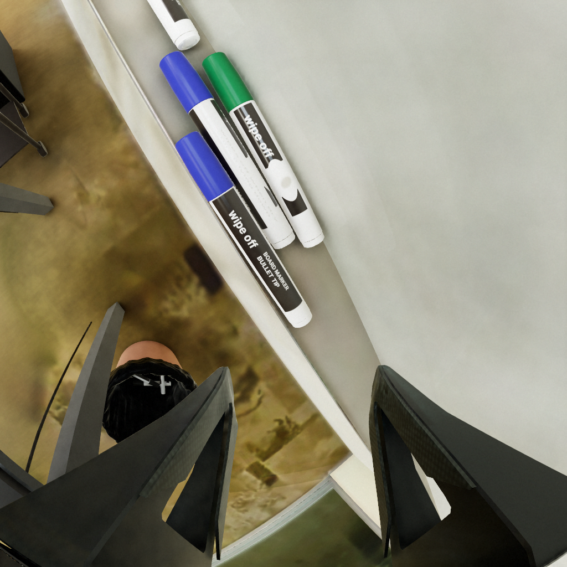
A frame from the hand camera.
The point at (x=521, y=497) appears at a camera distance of 0.026 m.
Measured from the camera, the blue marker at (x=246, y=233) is 0.163 m away.
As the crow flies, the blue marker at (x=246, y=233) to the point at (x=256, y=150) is 0.051 m.
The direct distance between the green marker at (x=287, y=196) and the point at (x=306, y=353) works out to 0.117 m.
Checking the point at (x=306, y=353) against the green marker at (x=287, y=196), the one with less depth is the green marker at (x=287, y=196).
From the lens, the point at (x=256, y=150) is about 0.160 m away.
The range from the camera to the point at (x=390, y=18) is 0.063 m.
